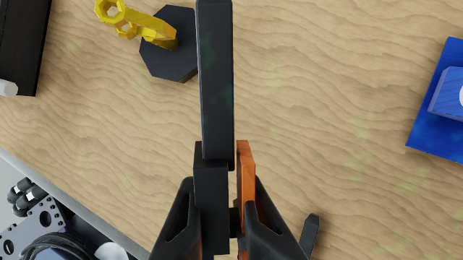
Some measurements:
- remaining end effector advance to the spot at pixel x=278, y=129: 3.6 in
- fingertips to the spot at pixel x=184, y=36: 0.7 in to the left, then 0.2 in up, then 5.2 in forward
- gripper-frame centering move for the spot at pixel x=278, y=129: 1.4 in to the right, then 1.6 in down
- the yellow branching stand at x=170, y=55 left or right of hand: left
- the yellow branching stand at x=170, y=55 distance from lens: 8.1 in
